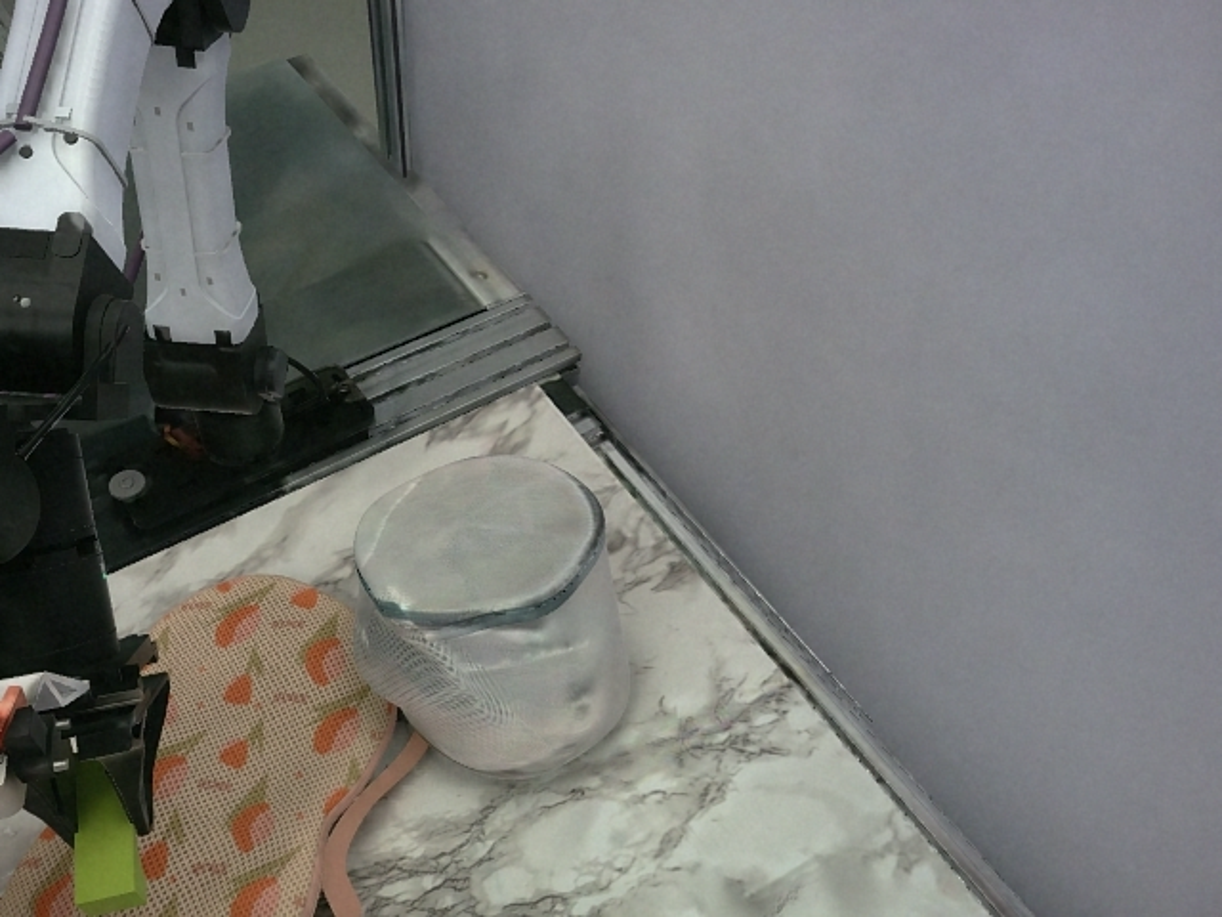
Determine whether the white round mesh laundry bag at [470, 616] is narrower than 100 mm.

No.

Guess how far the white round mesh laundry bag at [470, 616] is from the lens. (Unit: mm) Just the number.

639

